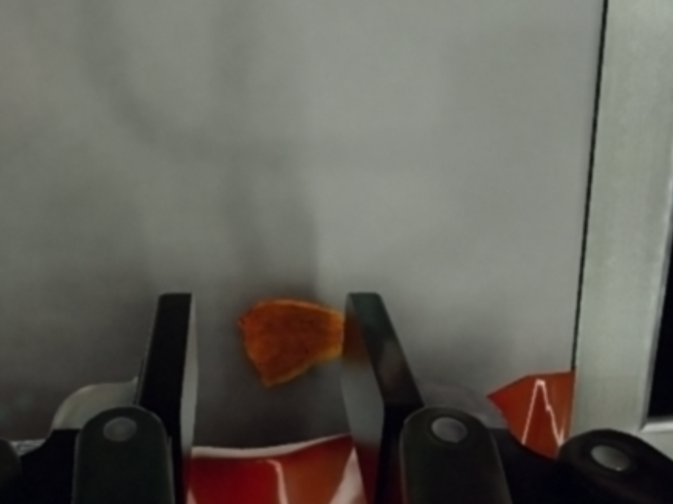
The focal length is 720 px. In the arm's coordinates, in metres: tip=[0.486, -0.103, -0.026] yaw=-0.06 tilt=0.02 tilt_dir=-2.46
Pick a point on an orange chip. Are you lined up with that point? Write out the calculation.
Orange chip: pixel (305, 340)
Spot straight below the gripper: (266, 306)
Offset right in the image ≈ 0.009 m
Offset up in the image ≈ -0.011 m
Image right, in the arm's axes = (cos(yaw), sin(yaw)) = (cos(-0.06), sin(-0.06)) = (0.998, -0.060)
Image up, in the arm's axes = (-sin(yaw), cos(yaw)) = (0.060, 0.998)
Move = offset right * image right + offset up * image up = 0.009 * (0.998, -0.060) + (-0.011) * (0.060, 0.998) = (0.008, -0.012) m
Target = tip + move = (0.486, -0.103) + (0.008, -0.012) = (0.494, -0.115) m
Distance to move = sqrt(0.008^2 + (-0.012)^2) = 0.014 m
Lined up (within 0.02 m)? 0.014 < 0.02, so yes
